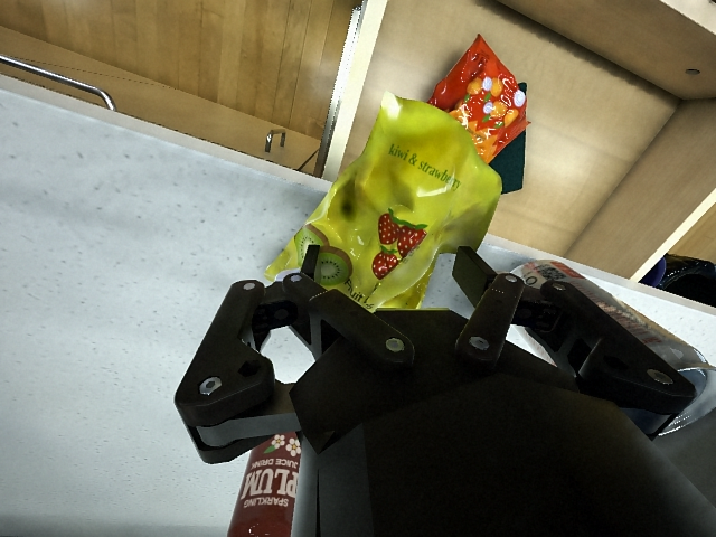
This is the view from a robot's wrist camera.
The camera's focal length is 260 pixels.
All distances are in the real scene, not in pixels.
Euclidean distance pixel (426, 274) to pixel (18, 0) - 1337 mm
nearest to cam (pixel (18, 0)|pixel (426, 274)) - pixel (426, 274)
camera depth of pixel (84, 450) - 297 mm
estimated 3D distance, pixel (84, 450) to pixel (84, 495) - 114 mm
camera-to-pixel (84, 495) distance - 345 mm
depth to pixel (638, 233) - 299 mm
